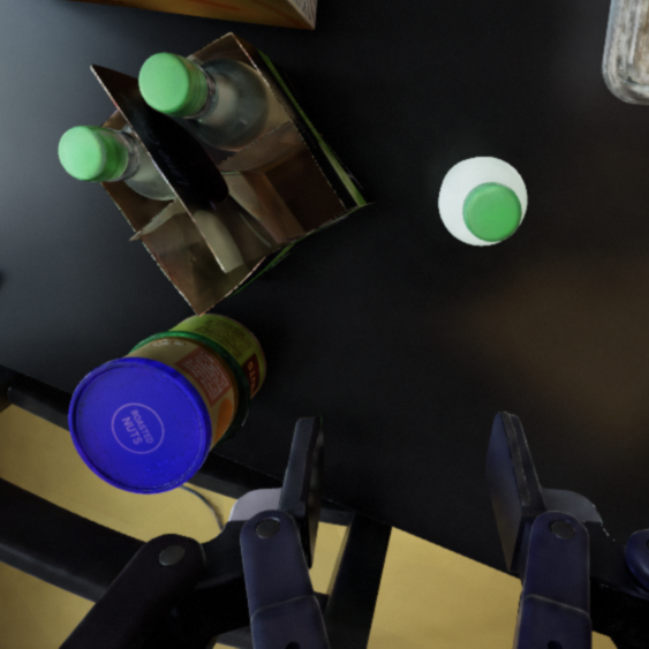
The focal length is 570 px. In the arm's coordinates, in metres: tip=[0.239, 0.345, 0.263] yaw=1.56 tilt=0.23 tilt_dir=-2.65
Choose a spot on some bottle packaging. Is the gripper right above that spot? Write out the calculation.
Bottle packaging: at (255, 205)
Spot straight below the gripper: (427, 267)
Gap right in the picture ≈ -0.105 m
Gap up in the picture ≈ 0.051 m
Picture right, in the arm's axes = (cos(yaw), sin(yaw)) = (cos(1.56), sin(1.56)) = (0.011, 1.000)
Picture up, in the arm's axes = (-sin(yaw), cos(yaw)) = (-1.000, 0.011)
Move = gap right * picture right + gap up * picture up = -0.105 * (0.011, 1.000) + 0.051 * (-1.000, 0.011) = (-0.052, -0.104) m
Target = tip + move = (0.239, 0.345) + (-0.052, -0.104) = (0.187, 0.241) m
Length of the move = sqrt((-0.052)^2 + (-0.104)^2) = 0.116 m
Lined up (within 0.02 m)? 0.116 >= 0.02, so no
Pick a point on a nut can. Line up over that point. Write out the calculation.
Nut can: at (156, 402)
Spot straight below the gripper: (427, 267)
Gap right in the picture ≈ -0.156 m
Gap up in the picture ≈ -0.062 m
Picture right, in the arm's axes = (cos(yaw), sin(yaw)) = (cos(1.56), sin(1.56)) = (0.011, 1.000)
Picture up, in the arm's axes = (-sin(yaw), cos(yaw)) = (-1.000, 0.011)
Move = gap right * picture right + gap up * picture up = -0.156 * (0.011, 1.000) + (-0.062) * (-1.000, 0.011) = (0.060, -0.157) m
Target = tip + move = (0.239, 0.345) + (0.060, -0.157) = (0.299, 0.188) m
Length of the move = sqrt(0.060^2 + (-0.157)^2) = 0.168 m
Lined up to begin with (within 0.02 m)? 0.168 >= 0.02, so no
